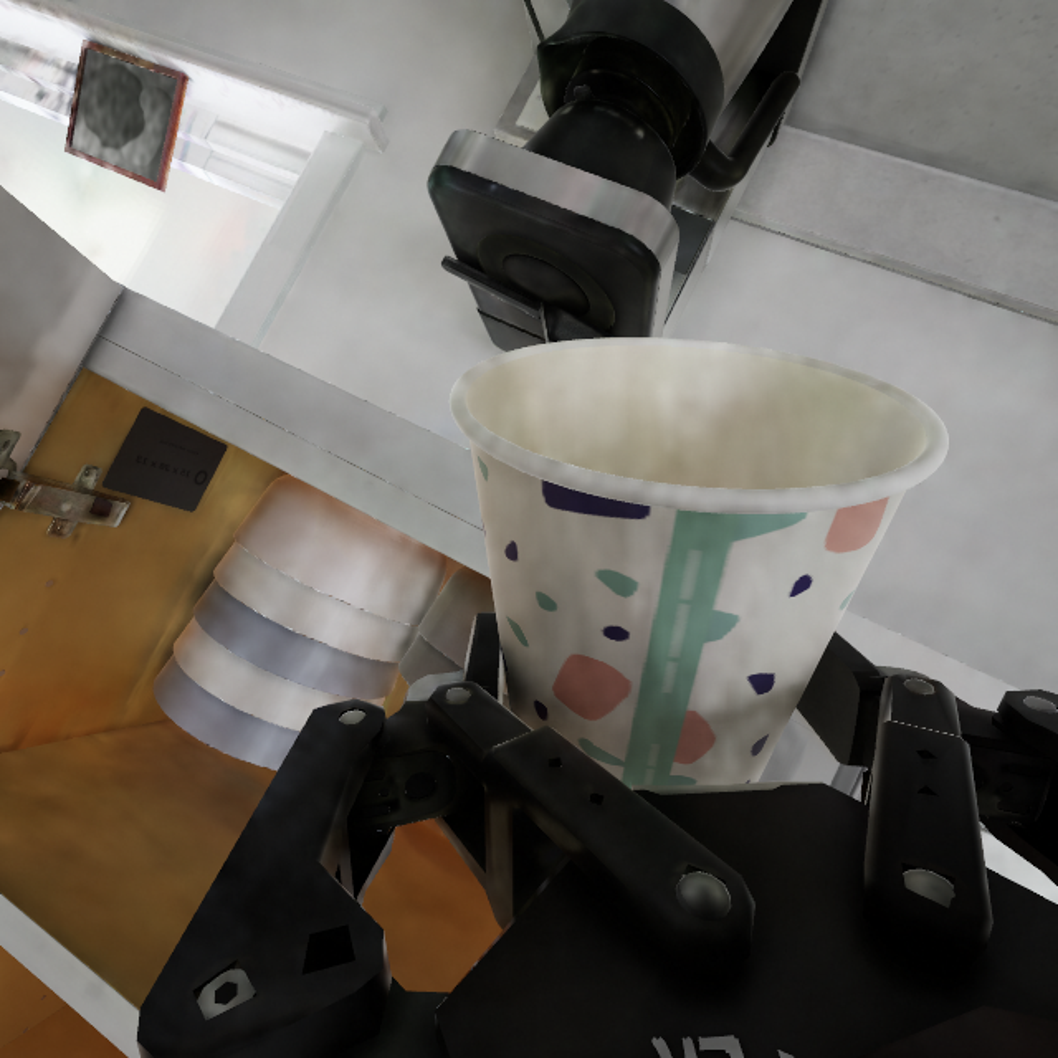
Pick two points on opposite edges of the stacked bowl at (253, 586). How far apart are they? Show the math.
Real size ≈ 3.3 cm
Edges: (301, 634), (321, 591)
Apparent size = √((321 − 301)² + (634 − 591)²) = 47 px
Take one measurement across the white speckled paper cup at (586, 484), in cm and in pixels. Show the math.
Real size ≈ 7.6 cm
Edges: (449, 405), (836, 628)
Apparent size = √((836 − 449)² + (628 − 405)²) = 447 px
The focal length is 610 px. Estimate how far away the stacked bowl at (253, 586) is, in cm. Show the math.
Distance = focal length × real size ÷ apparent size = 610 × 3.3 ÷ 47 = 42.8 cm
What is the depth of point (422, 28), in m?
0.766
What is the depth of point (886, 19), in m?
0.502
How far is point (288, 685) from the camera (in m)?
0.437
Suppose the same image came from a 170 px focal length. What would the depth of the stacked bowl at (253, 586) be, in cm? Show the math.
Distance = focal length × real size ÷ apparent size = 170 × 3.3 ÷ 47 = 11.9 cm
